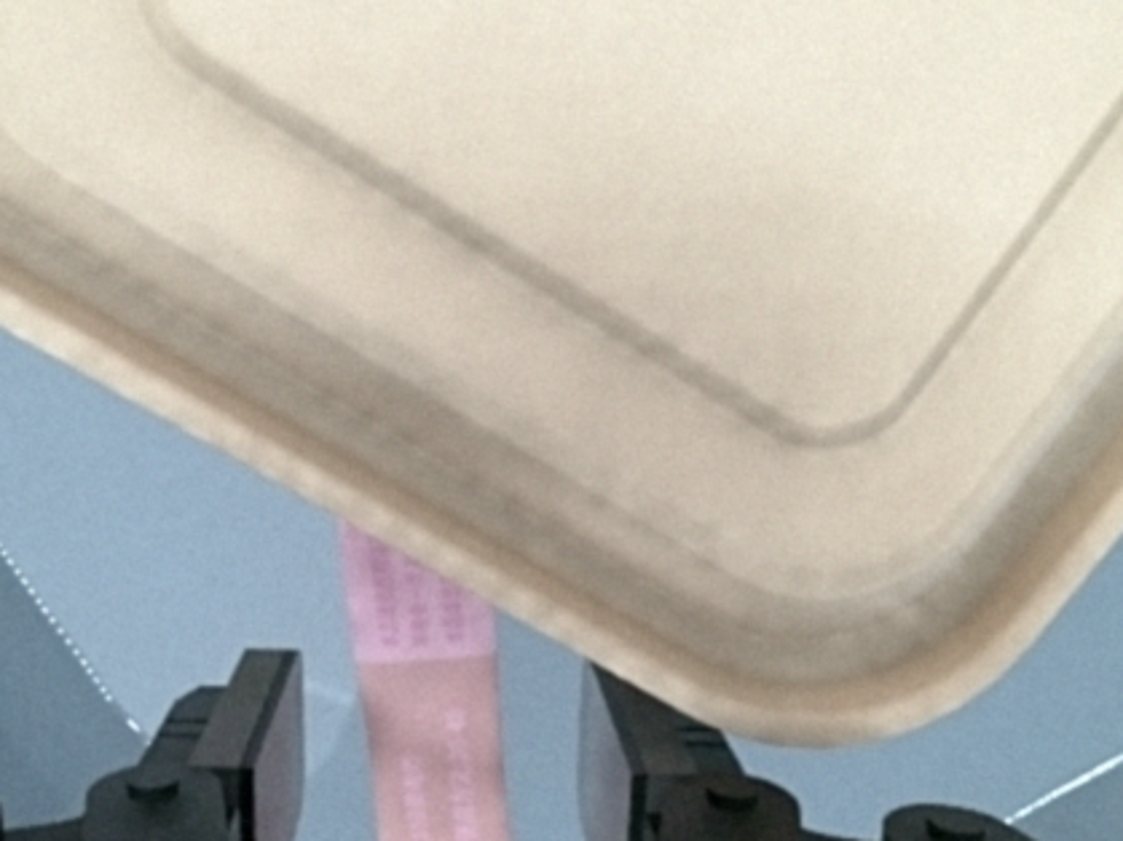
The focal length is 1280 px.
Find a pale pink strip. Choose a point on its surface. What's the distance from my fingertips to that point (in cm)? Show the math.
Where the fingertips would meet: pixel (441, 743), depth ≈ 15.6 cm
Pale pink strip: pixel (408, 603), depth ≈ 15.6 cm
Ahead = object depth − fingertip depth = 15.6 − 15.6 = 0.0 cm
Right of the fingertips ≈ -0.4 cm
Down from the fingertips ≈ -1.7 cm
Straight-line distance = √(ahead² + right² + down²) = √(0.0² + (-0.4)² + (-1.7)²) = 1.7 cm
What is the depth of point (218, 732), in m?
0.13
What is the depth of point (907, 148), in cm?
9.8
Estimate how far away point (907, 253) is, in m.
0.10
